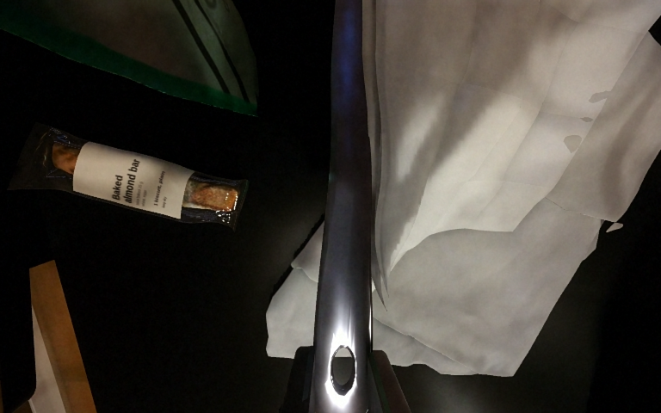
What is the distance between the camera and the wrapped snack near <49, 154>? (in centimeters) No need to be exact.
14 centimeters
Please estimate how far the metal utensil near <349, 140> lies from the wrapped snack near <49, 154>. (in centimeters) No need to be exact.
21 centimeters
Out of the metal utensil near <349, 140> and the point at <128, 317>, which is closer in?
the metal utensil near <349, 140>
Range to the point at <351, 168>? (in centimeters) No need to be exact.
6 centimeters
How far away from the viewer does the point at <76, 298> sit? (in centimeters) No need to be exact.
19 centimeters
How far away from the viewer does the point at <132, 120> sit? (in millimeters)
161 millimeters
